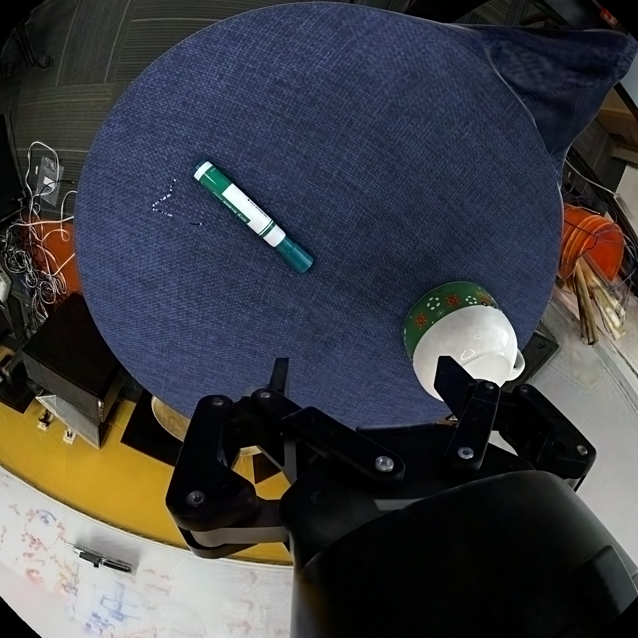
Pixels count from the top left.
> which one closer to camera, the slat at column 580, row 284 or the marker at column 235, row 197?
The marker
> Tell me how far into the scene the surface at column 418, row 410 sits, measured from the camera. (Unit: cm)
42.2 centimetres
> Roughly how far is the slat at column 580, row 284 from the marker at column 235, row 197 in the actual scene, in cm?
100.1 centimetres
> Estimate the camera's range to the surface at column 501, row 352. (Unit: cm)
22.8 centimetres
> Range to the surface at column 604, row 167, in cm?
73.6 centimetres
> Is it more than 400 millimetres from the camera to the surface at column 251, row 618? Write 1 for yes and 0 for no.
1
